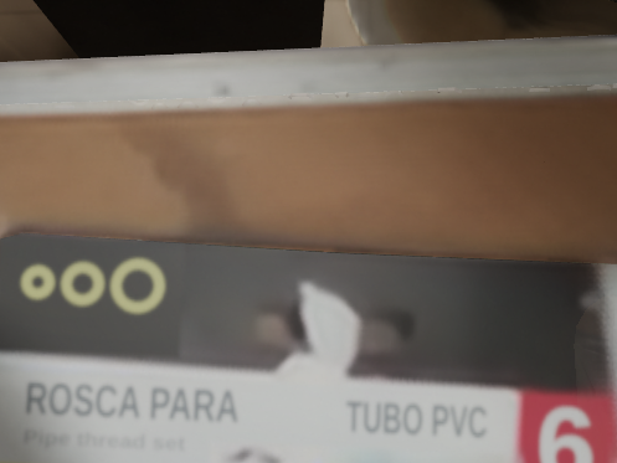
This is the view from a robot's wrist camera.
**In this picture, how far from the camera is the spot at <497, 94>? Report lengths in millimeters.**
Approx. 163 mm

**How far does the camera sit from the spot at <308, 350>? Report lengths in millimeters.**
Approx. 154 mm

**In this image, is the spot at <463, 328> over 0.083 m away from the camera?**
Yes

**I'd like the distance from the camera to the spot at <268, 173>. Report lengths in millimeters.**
Approx. 160 mm

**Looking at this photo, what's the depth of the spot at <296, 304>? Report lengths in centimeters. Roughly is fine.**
Approx. 16 cm

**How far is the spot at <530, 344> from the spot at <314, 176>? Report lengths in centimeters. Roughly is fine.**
Approx. 5 cm

